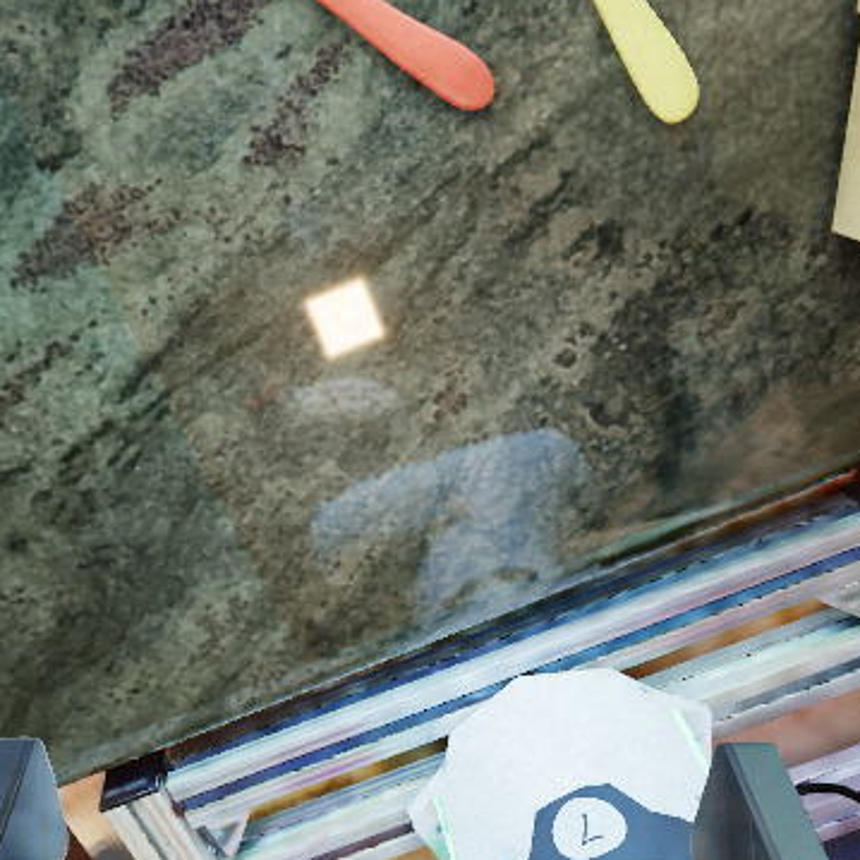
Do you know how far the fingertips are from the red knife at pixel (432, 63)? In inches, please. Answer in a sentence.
The red knife at pixel (432, 63) lies roughly 12.9 in from the fingertips.

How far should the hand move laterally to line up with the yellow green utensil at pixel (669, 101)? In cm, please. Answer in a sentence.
The arm's lateral step to align the jaws with the yellow green utensil at pixel (669, 101) is 12.0 cm to the right.

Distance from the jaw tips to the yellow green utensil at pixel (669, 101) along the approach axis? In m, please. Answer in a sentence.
The along-axis distance from the fingertips to the yellow green utensil at pixel (669, 101) works out to 0.336 m.

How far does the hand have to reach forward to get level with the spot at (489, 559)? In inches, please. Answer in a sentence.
The spot at (489, 559) lies ahead of the gripper tips, along the gripper axis, by 11.9 in.

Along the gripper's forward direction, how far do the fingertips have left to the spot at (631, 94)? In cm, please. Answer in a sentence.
The spot at (631, 94) lies ahead of the gripper tips, along the gripper axis, by 34.0 cm.

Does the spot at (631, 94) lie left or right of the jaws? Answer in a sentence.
To line up with the spot at (631, 94), the gripper must shift right.

